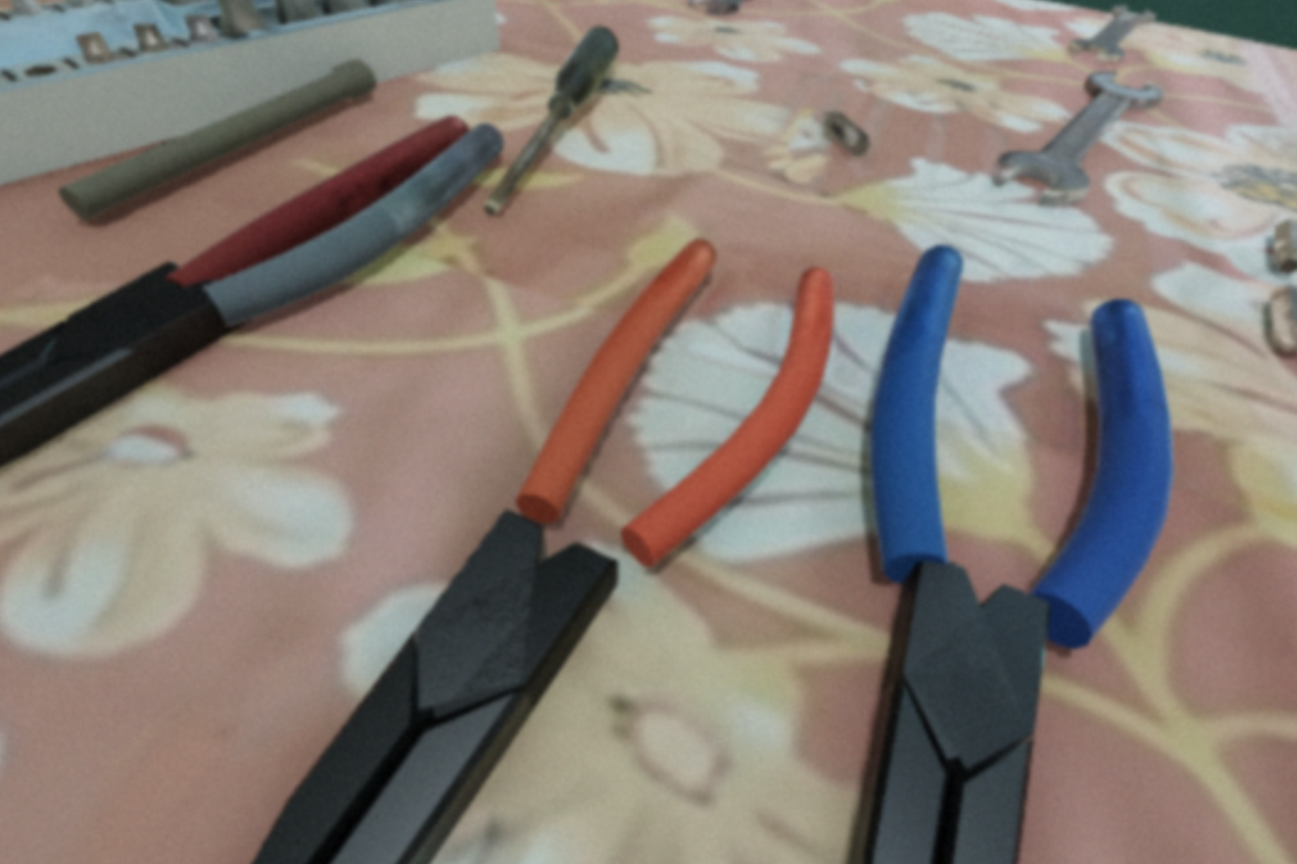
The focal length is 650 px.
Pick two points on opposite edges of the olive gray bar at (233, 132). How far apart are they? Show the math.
Physical size: about 9.6 cm
Edges: (66, 206), (372, 71)
Apparent size = sqrt((372 - 66)^2 + (206 - 71)^2) = 334 px
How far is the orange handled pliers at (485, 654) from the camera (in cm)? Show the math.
Physical size: about 1.9 cm
Edges: (426, 615), (544, 694)
Apparent size = sqrt((544 - 426)^2 + (694 - 615)^2) = 142 px
Distance from the camera = focal length * physical size / apparent size = 650 * 1.9 / 142 = 8.7 cm
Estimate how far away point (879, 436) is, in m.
0.12
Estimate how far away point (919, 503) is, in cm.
10.4
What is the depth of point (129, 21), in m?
0.20
